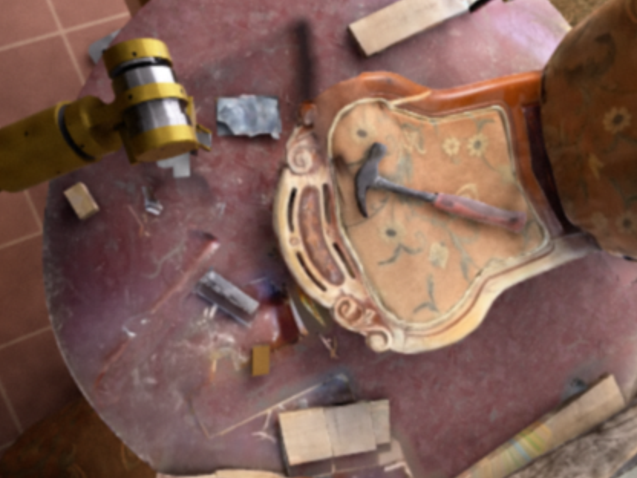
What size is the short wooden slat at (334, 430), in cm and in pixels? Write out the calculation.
Physical size ≈ 20.3 cm
Edges: (283, 438), (388, 422)
Apparent size = √((388 − 283)² + (438 − 422)²) = 106 px
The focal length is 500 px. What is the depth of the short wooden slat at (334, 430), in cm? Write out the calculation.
Distance = focal length × physical size / apparent size = 500 × 20.3 / 106 = 95.8 cm
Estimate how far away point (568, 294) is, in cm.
107.6
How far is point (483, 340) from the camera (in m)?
1.03
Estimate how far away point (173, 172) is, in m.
0.87
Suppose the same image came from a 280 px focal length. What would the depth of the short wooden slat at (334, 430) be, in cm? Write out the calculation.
Distance = focal length × physical size / apparent size = 280 × 20.3 / 106 = 53.6 cm
